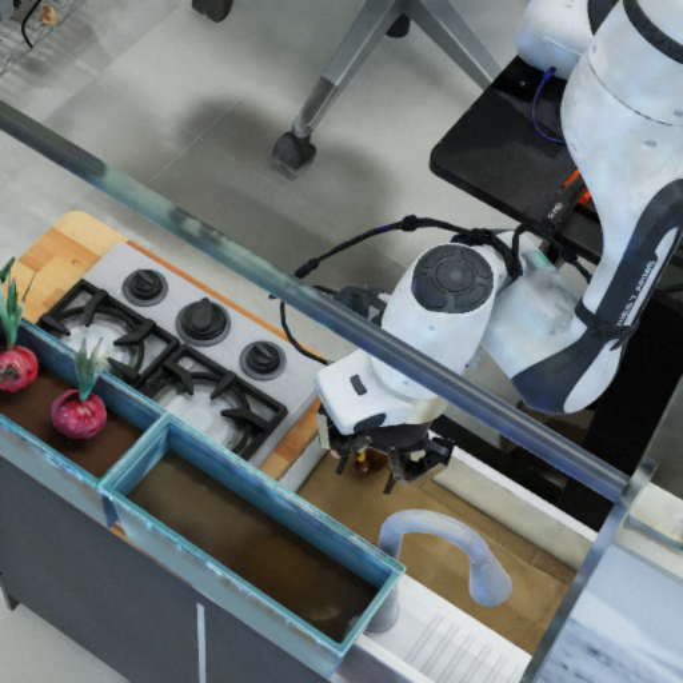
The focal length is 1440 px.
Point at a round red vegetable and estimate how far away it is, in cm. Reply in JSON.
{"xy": [68, 419], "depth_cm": 130.5}
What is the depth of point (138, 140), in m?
2.468
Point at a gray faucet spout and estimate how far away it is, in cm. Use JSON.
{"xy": [492, 580], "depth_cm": 125.2}
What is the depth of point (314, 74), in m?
2.581
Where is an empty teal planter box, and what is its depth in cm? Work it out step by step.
Location: (199, 503)
Edges: (125, 455), (368, 624)
Apparent size = √((368 − 125)² + (624 − 455)²) = 296 px
True size ≈ 26.3 cm
Distance from the camera = focal length × true size / apparent size = 1440 × 26.3 / 296 = 127.9 cm
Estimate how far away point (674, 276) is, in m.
1.469
